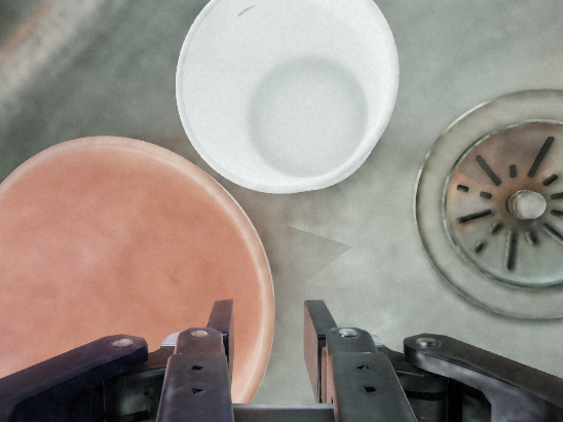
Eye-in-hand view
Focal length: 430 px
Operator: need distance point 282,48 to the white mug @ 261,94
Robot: 3.0 cm
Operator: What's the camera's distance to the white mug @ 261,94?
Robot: 23.6 cm
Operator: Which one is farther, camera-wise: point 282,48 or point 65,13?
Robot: point 65,13
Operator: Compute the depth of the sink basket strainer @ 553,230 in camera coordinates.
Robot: 24.3 cm
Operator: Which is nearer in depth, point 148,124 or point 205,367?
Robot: point 205,367
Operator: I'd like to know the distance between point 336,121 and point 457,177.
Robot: 7.2 cm
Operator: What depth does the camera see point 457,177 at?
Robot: 23.9 cm
